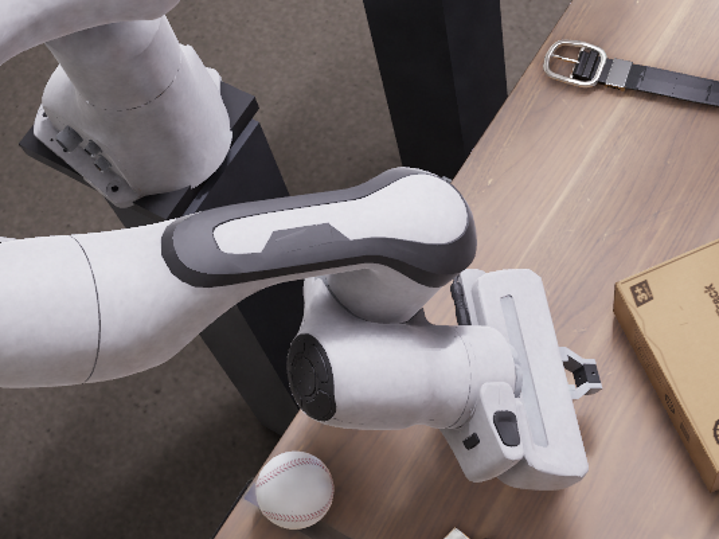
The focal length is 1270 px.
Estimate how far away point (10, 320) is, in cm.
86.0
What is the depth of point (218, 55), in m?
2.502
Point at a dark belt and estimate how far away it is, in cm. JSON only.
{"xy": [624, 74], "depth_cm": 135.5}
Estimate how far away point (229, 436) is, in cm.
218.0
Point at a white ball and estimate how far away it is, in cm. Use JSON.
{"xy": [284, 483], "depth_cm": 114.6}
